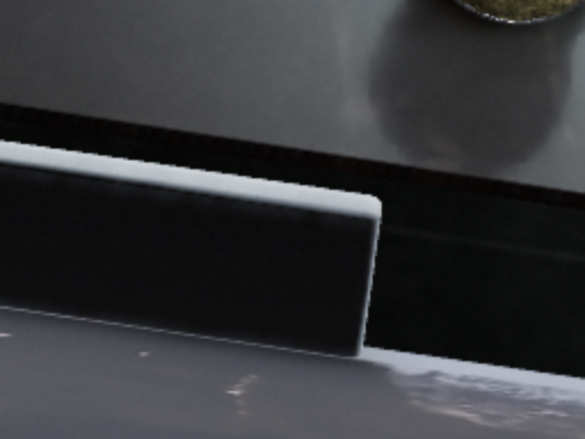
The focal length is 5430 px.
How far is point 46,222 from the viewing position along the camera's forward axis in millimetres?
1888

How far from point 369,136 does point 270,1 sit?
71 millimetres

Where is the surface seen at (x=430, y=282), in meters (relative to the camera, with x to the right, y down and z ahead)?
(0.076, 0.035, 2.986)

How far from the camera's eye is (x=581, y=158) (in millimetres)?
2222

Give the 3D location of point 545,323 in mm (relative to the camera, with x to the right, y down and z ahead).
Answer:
(139, 57, 2981)

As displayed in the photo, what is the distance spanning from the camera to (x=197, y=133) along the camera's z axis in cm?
221.6

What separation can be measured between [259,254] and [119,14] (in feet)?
1.192

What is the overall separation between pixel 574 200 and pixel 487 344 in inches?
29.75

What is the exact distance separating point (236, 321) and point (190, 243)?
0.241 feet

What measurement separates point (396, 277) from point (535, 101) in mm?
762

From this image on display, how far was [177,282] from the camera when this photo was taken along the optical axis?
1925mm

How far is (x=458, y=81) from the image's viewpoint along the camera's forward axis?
7.320 ft

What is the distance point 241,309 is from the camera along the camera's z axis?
1941mm

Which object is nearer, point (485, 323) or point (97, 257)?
point (97, 257)

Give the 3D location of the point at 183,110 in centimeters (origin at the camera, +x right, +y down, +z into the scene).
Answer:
(-4.4, -4.4, 221.9)

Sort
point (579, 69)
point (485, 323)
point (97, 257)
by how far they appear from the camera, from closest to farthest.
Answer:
point (97, 257), point (579, 69), point (485, 323)

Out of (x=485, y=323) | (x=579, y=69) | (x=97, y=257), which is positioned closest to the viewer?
(x=97, y=257)

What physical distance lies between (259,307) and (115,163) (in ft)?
0.381

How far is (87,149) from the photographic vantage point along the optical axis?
3004 millimetres

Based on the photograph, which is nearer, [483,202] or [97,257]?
[97,257]

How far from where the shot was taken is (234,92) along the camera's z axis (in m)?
2.223

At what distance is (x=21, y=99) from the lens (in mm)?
2217
